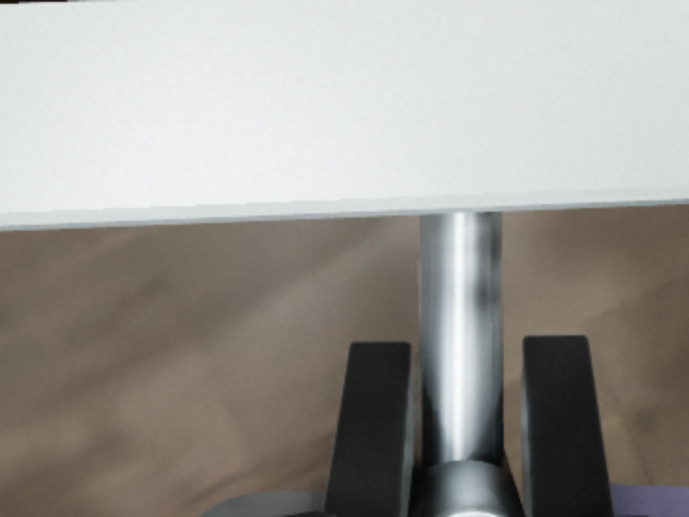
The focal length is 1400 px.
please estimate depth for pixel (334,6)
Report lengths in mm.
about 117mm
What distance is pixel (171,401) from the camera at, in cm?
about 84.6cm
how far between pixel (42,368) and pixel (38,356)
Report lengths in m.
about 0.007m
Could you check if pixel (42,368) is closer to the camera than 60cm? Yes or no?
no
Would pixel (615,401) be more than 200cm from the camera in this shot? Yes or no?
no
